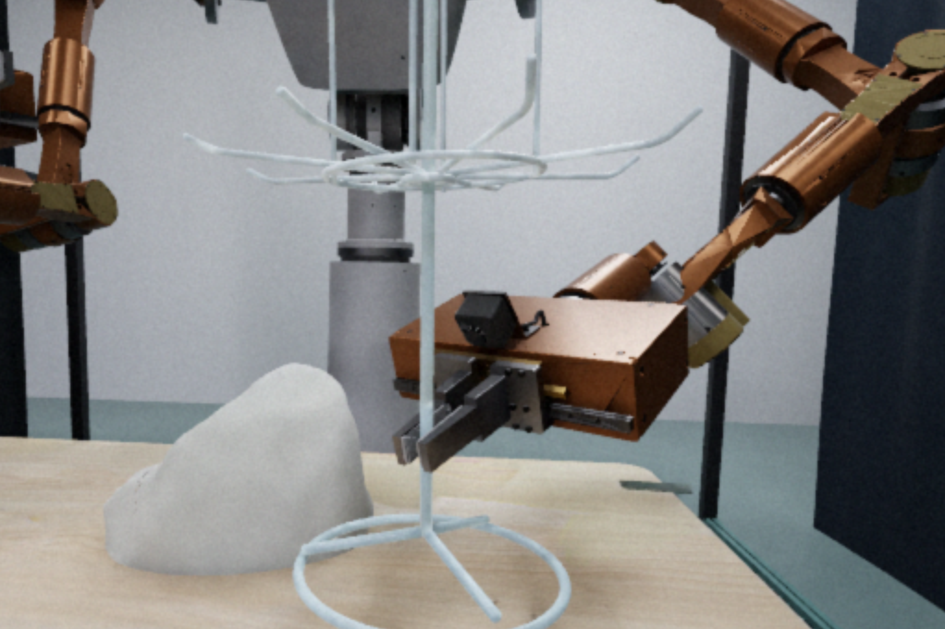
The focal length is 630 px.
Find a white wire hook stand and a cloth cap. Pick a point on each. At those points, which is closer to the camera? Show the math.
White wire hook stand: at (457, 176), depth: about 30.0 cm
Cloth cap: at (306, 433), depth: about 42.6 cm
Depths: 30.0 < 42.6
Answer: white wire hook stand
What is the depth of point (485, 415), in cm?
32.6
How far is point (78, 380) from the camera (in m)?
2.017
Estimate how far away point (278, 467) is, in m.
0.410
